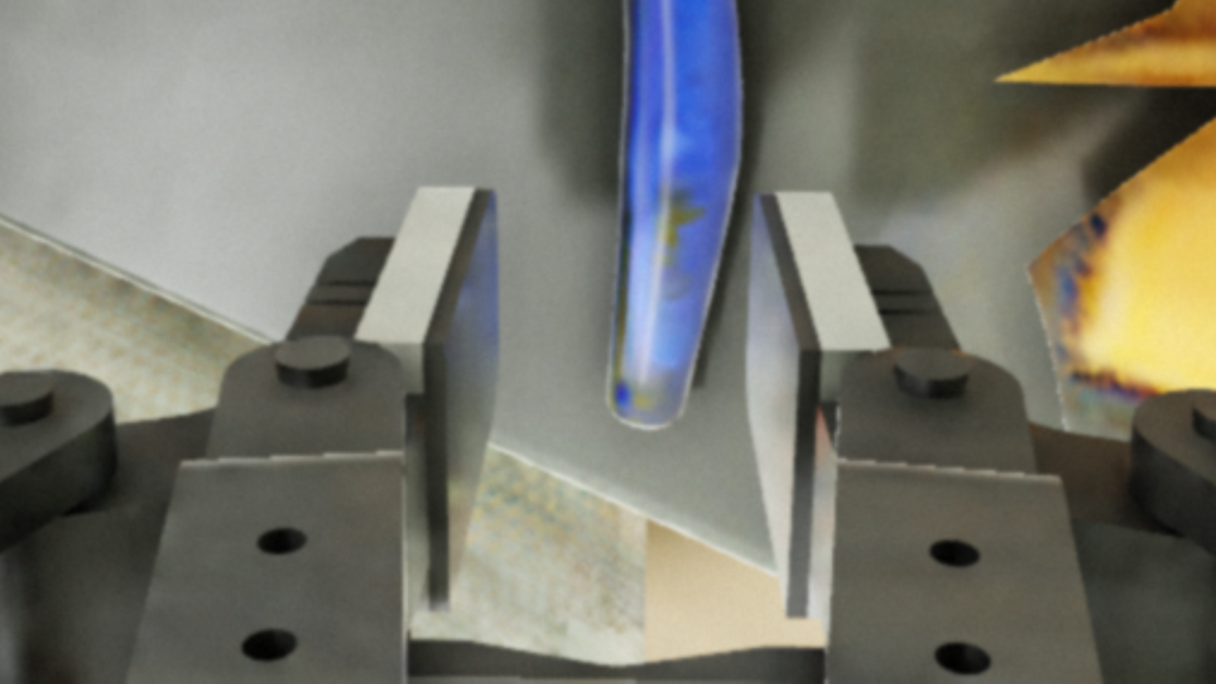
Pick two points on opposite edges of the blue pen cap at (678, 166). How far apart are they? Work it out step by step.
Physical size: about 1.2 cm
Edges: (621, 165), (738, 168)
Apparent size = sqrt((738 - 621)^2 + (168 - 165)^2) = 117 px
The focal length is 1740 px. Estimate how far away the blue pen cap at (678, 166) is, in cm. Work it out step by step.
Depth = focal length * physical size / apparent size = 1740 * 1.2 / 117 = 17.8 cm
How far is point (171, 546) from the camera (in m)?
0.086
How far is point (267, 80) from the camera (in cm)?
18.2
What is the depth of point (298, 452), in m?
0.106
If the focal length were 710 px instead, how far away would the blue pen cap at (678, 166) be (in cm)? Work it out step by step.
Depth = focal length * physical size / apparent size = 710 * 1.2 / 117 = 7.3 cm
